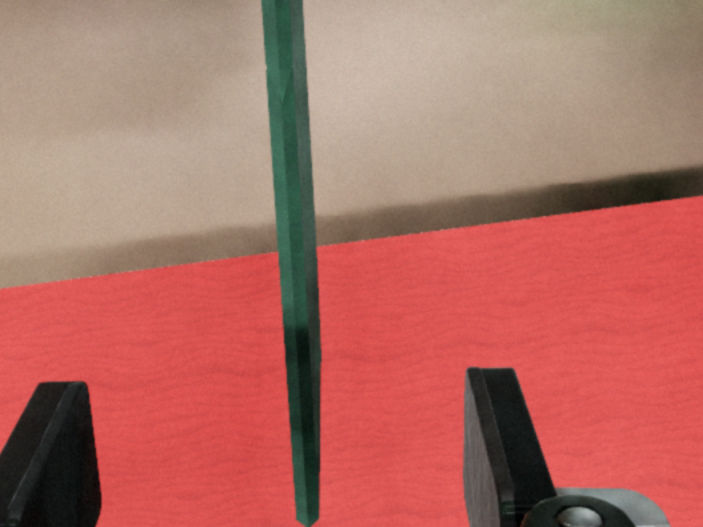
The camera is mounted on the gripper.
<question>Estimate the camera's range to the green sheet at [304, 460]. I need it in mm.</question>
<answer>189</answer>
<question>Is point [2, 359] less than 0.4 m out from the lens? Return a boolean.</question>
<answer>false</answer>
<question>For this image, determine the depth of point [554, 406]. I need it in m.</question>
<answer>0.568</answer>
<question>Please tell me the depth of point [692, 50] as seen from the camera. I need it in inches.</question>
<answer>28.1</answer>
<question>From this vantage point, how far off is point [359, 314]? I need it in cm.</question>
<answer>58.2</answer>
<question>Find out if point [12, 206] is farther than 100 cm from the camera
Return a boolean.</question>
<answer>false</answer>
